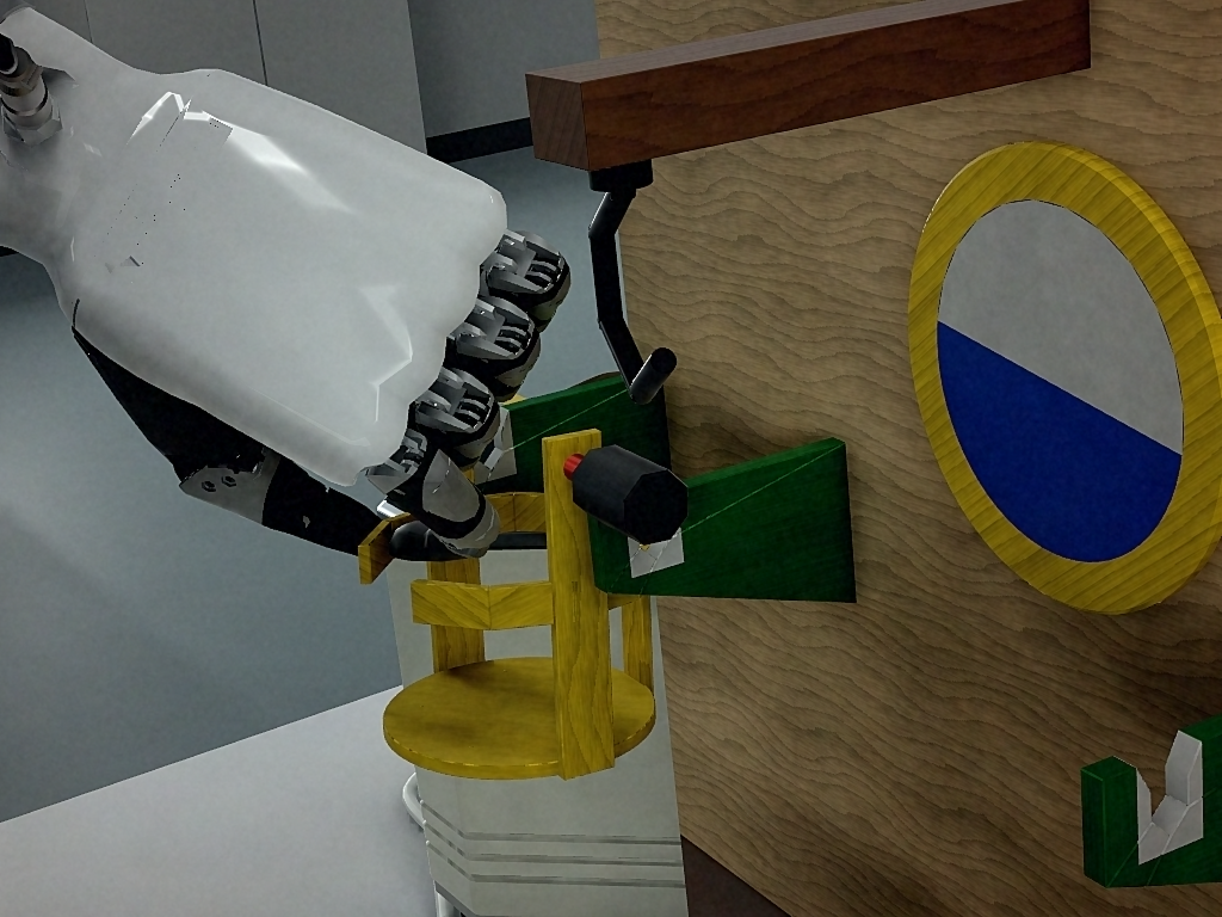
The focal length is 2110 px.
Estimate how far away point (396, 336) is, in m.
0.499
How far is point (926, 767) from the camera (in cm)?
54.5
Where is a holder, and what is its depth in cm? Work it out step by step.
Location: (576, 708)
Edge pixels: (509, 779), (564, 433)
Span in the image = √((564 − 509)² + (779 − 433)²) = 350 px
True span ≈ 9.2 cm
Distance from the camera = focal length × true span ÷ span in the image = 2110 × 9.2 ÷ 350 = 55.5 cm
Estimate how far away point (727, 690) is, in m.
0.632
